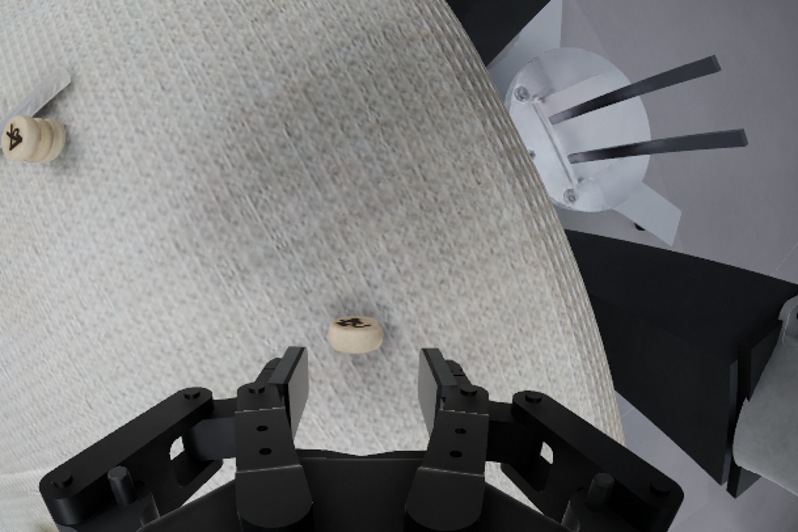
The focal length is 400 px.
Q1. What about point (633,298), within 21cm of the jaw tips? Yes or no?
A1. no

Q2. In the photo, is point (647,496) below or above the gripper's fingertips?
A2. In the photo, point (647,496) is below the gripper's fingertips.

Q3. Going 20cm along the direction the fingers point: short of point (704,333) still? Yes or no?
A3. no

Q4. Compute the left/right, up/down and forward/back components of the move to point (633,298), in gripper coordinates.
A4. In the gripper's frame, the offset from the fingertips to point (633,298) is 29.2cm to the right, 1.9cm down and 22.0cm forward.

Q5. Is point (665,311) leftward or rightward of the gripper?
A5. To reach point (665,311), the hand has to go right.

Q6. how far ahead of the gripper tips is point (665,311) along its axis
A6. The remaining forward travel before the fingers are even with point (665,311) is 16.5cm.

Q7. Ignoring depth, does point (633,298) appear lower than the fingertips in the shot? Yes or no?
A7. No.

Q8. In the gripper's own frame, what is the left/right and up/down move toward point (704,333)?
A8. The alignment correction needed for point (704,333) in the end effector's frame is 28.9cm to the right and 2.2cm down.

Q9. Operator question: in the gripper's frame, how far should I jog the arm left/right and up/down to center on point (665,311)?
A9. Aligning the claw with point (665,311) in the gripper frame takes 29.3cm to the right and 1.9cm down.

